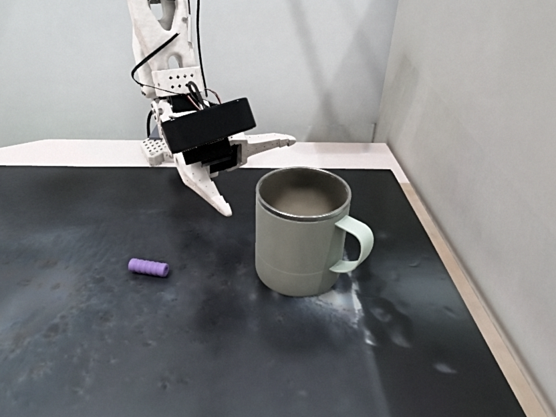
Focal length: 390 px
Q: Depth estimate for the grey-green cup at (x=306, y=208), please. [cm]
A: 40.9 centimetres.
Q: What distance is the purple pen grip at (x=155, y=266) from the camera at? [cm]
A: 38.4 centimetres.
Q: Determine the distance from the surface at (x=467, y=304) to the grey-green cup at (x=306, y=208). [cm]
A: 18.3 centimetres.
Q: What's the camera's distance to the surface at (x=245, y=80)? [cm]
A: 66.9 centimetres.
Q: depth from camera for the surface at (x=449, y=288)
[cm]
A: 38.4 centimetres.
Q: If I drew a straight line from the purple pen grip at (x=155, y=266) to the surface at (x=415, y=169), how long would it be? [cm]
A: 36.0 centimetres.
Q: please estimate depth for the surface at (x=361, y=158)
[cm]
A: 61.1 centimetres.
